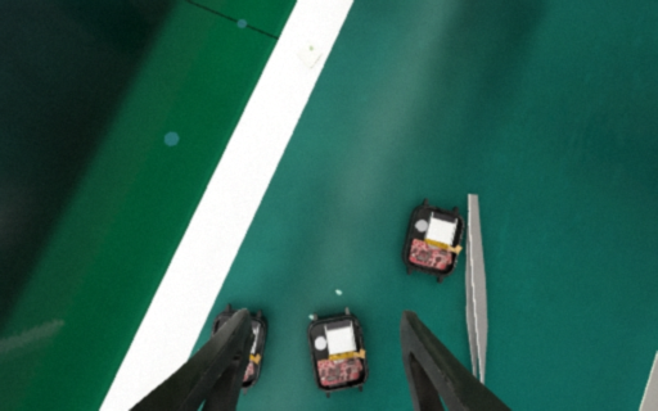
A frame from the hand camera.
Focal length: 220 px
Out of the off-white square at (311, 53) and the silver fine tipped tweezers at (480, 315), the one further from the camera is the off-white square.
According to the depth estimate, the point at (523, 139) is 0.166 m from the camera.
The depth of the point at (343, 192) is 0.162 m.
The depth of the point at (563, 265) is 0.159 m.
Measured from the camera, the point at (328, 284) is 0.157 m away.
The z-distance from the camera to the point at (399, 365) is 0.153 m.
